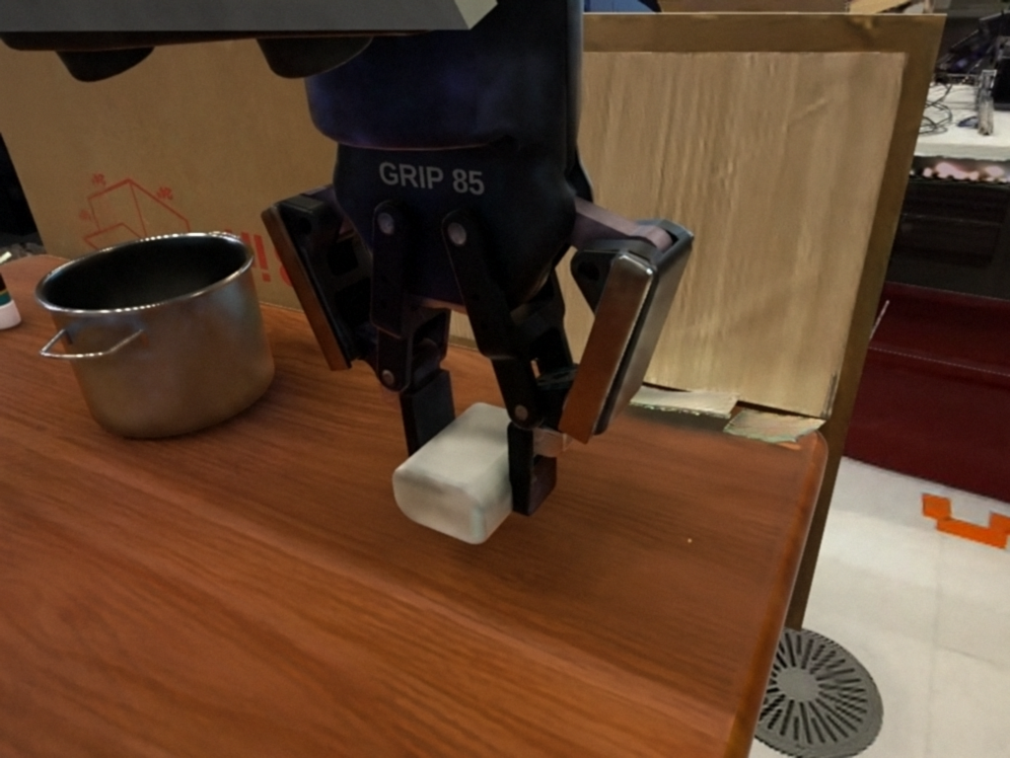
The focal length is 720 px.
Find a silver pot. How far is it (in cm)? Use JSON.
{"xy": [139, 302], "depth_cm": 39.0}
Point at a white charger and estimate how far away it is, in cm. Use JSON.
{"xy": [447, 472], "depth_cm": 23.7}
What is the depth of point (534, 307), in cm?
22.3
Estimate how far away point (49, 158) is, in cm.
52.6
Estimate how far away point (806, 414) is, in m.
0.327
